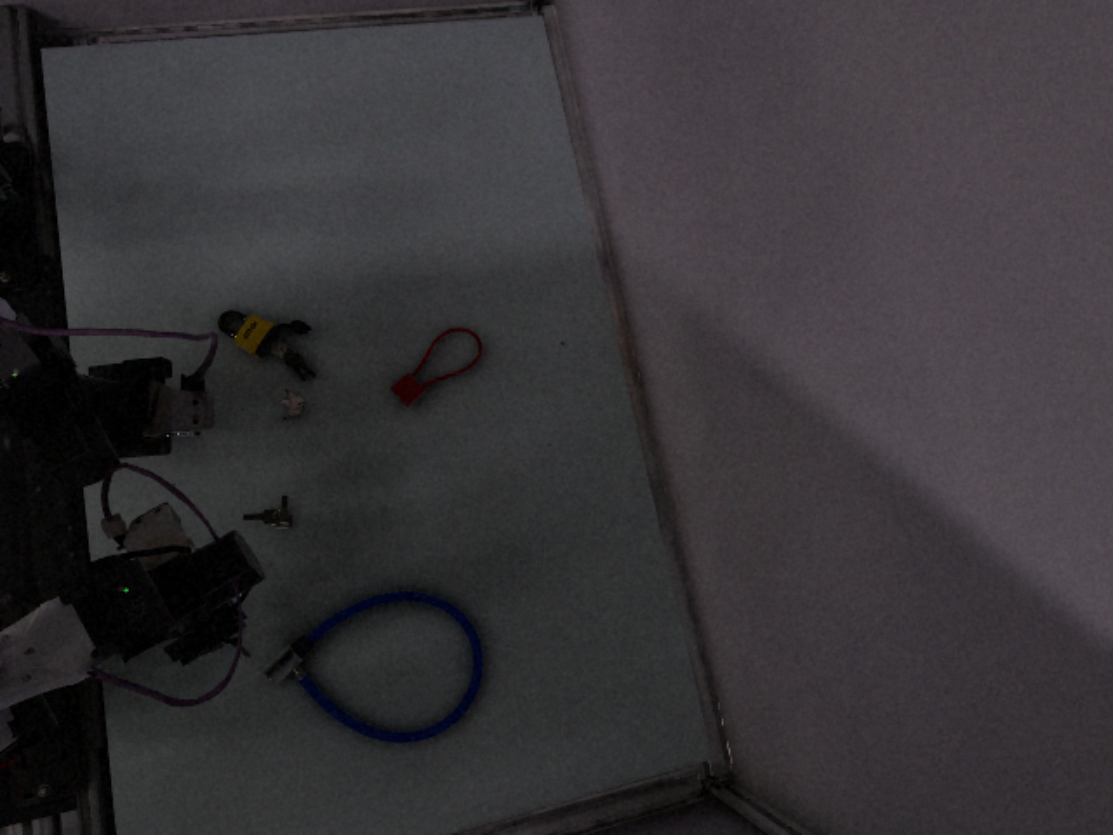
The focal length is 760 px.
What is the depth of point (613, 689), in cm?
97.8
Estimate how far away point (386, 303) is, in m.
1.04
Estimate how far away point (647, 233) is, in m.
0.97
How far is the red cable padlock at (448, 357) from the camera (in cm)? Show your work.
Actual size ~ 14.0 cm
Edges: (403, 403), (474, 332)
Size in the image = sqrt((474 - 403)**2 + (403 - 332)**2) = 100 px
Depth = focal length * actual size / size in the image = 760 * 14.0 / 100 = 106.4 cm
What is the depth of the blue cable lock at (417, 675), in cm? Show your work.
Actual size ~ 20.5 cm
Edges: (325, 620), (469, 707)
Size in the image = sqrt((469 - 325)**2 + (707 - 620)**2) = 168 px
Depth = focal length * actual size / size in the image = 760 * 20.5 / 168 = 92.7 cm
